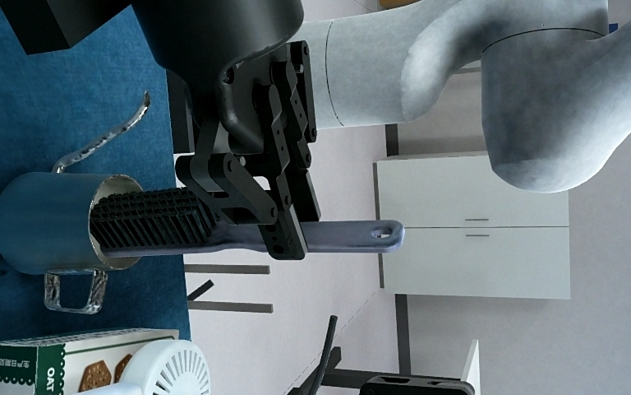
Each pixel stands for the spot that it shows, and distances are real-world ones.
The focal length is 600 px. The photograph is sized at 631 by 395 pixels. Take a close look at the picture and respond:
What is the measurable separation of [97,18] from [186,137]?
1.107 ft

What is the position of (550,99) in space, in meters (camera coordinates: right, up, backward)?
(0.191, 0.080, -0.487)

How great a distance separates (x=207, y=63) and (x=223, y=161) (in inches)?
1.68

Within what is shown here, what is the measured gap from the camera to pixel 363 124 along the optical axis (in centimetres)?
60.6

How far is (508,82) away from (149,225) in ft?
1.066

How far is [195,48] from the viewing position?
0.829ft

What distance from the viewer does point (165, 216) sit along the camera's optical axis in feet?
1.174

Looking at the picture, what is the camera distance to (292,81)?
308 mm

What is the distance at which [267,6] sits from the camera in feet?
0.827

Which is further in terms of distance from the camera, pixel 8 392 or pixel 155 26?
pixel 8 392

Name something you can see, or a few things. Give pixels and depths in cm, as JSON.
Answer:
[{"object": "silver metal pitcher", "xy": [60, 247], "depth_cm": 37.7}]

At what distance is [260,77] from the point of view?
0.293 metres

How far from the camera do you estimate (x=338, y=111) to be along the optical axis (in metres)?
0.585

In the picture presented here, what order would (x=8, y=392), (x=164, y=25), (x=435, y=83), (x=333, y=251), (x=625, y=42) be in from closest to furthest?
(x=164, y=25) → (x=333, y=251) → (x=8, y=392) → (x=625, y=42) → (x=435, y=83)

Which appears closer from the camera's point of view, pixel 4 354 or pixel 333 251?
pixel 333 251

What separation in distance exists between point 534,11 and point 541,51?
0.036 meters

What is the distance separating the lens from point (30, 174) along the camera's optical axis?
40.8cm

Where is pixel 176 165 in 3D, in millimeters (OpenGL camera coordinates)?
(-61, 14, -262)
